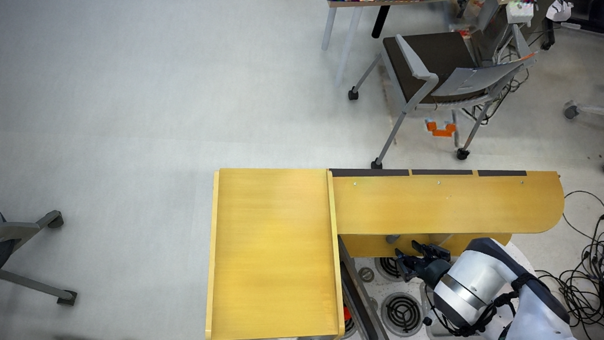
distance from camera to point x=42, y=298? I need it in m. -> 1.82
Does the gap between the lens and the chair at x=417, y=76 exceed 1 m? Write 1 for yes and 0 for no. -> 1
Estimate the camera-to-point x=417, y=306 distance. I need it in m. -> 1.40
